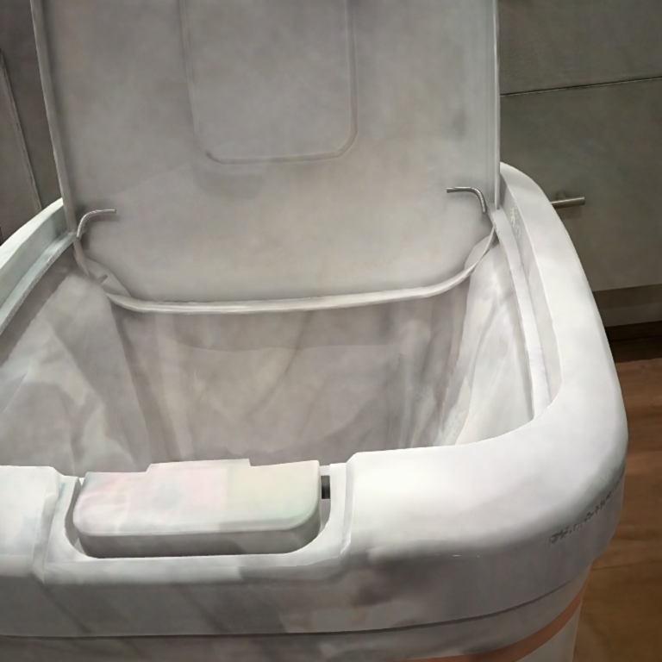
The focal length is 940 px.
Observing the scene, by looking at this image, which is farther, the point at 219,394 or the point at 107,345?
the point at 219,394

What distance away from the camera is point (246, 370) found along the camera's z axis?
644mm

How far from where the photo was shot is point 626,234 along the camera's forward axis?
4.328 feet

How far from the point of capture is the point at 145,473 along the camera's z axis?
33.4 centimetres

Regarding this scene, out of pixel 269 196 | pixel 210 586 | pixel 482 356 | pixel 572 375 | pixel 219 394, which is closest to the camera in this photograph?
pixel 210 586

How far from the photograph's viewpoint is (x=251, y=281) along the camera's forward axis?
23.41 inches

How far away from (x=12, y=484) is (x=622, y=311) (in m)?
1.28

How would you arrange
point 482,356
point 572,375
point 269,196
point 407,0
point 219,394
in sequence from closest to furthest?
point 572,375 < point 482,356 < point 407,0 < point 269,196 < point 219,394

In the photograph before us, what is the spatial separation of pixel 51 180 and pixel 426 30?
31.35 inches

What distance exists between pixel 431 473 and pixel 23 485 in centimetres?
14.2

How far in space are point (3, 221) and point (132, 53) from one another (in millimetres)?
741

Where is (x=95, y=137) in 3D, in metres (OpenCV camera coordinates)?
(-0.144, -0.118, 0.578)

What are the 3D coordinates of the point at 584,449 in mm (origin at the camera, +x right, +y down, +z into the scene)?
(89, 42, 332)

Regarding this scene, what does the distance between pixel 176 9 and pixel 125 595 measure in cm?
38.0

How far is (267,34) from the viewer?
0.56m

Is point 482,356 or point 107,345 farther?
point 107,345

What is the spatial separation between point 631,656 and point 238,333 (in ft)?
1.93

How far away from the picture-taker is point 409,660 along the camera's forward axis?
0.34m

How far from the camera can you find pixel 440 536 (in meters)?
0.30

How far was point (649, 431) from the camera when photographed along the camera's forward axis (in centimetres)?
127.5

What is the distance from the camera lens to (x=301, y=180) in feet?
1.91

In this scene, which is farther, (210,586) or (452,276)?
(452,276)

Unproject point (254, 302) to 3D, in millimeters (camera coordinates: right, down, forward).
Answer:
(-48, -18, 592)
